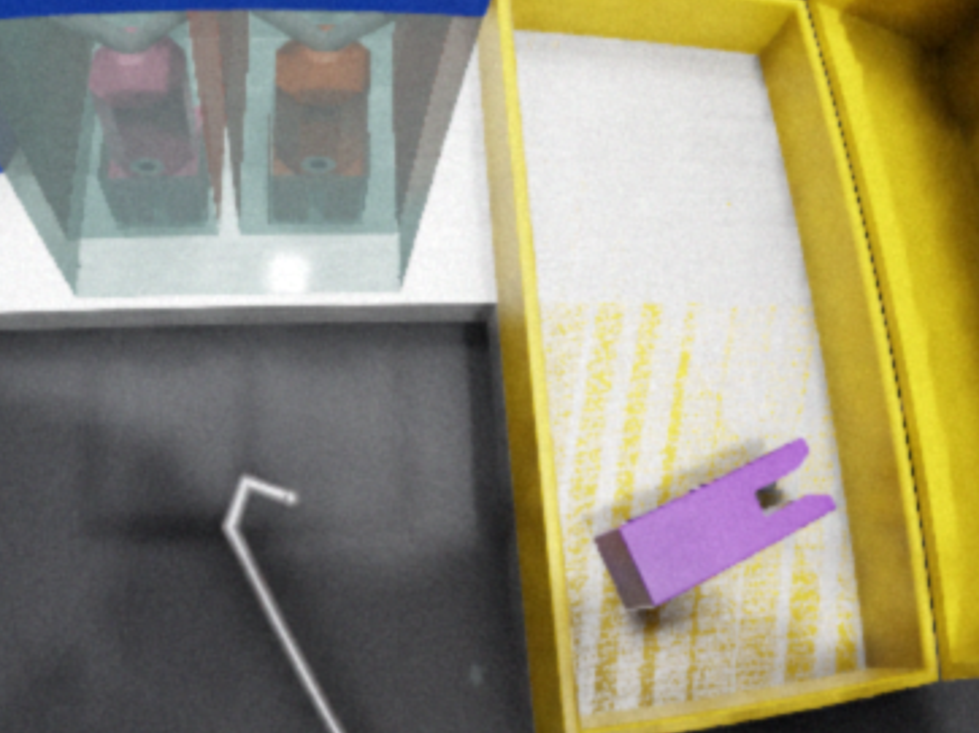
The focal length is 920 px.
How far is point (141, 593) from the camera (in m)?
0.154
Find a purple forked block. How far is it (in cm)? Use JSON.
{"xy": [672, 539], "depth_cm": 15.3}
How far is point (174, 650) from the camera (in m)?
0.153
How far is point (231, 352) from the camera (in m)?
0.171
